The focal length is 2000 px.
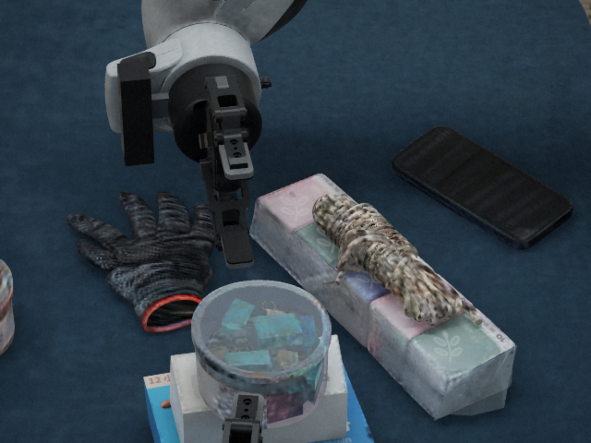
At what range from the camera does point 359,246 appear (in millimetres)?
1699

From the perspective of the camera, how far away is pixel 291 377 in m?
1.474

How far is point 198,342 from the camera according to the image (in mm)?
1496

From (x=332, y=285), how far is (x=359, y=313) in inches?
1.53

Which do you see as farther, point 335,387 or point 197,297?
point 197,297

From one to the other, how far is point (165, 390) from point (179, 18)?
32.9 centimetres

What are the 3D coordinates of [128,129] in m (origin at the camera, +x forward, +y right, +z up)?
(1.670, -0.139, 0.077)

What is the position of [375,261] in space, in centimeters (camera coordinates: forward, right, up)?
(168.4, 6.7, -3.4)

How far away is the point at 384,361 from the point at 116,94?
1.044 feet

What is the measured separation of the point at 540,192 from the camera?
1859 mm

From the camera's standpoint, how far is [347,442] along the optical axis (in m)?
1.565

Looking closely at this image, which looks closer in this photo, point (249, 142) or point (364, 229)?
point (249, 142)

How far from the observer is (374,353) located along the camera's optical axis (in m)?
1.704

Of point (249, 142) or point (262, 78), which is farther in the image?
point (262, 78)

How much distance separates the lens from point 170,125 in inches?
67.42

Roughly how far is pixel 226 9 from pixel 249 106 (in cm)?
10.9

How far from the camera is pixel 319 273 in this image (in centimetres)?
173.9
